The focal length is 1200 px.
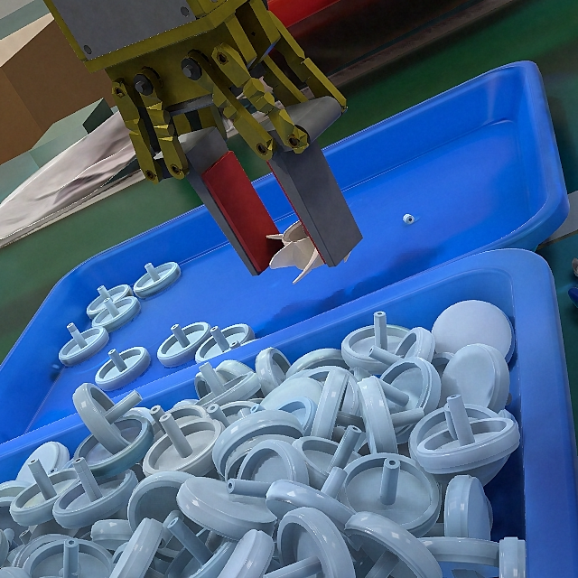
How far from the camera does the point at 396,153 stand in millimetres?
718

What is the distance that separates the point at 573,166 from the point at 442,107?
13.5cm

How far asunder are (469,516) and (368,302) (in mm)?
170

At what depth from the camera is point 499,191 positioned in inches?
23.63

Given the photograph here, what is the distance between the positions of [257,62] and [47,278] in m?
0.44

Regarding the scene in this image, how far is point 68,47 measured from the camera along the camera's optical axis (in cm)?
162.2

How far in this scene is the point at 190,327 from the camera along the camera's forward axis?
63.6 cm

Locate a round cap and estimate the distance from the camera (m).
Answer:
(442, 457), 0.354 m

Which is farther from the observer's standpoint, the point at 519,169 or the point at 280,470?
the point at 519,169

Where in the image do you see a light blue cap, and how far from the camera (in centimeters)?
(85, 500), 43.5 centimeters

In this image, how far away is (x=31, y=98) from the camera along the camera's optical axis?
1.46 metres

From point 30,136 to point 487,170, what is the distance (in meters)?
0.93

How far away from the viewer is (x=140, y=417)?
0.45 meters

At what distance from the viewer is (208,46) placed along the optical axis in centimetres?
49.4

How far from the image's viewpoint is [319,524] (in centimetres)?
32.2

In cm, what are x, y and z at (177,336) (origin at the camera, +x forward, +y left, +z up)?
(62.2, 5.8, -2.5)

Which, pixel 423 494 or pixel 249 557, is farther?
pixel 423 494

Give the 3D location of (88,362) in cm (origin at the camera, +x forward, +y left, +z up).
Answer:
(69.0, 11.6, -4.2)

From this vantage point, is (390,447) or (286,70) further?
(286,70)
